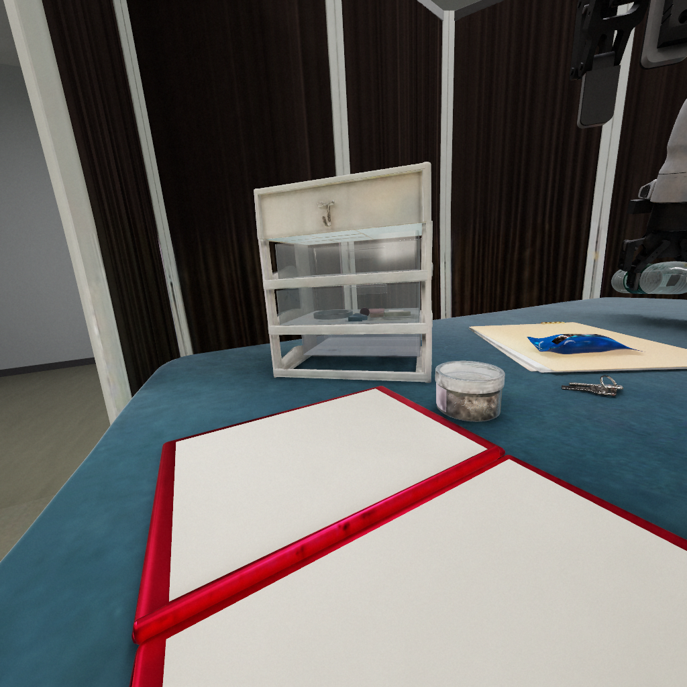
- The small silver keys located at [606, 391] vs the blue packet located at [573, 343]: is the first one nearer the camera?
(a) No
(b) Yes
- b
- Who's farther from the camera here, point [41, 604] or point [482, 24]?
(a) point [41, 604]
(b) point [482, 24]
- b
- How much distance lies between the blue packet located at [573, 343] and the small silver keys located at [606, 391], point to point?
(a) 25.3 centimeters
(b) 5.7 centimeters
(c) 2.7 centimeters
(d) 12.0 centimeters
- d
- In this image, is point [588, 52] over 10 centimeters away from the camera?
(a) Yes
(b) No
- a
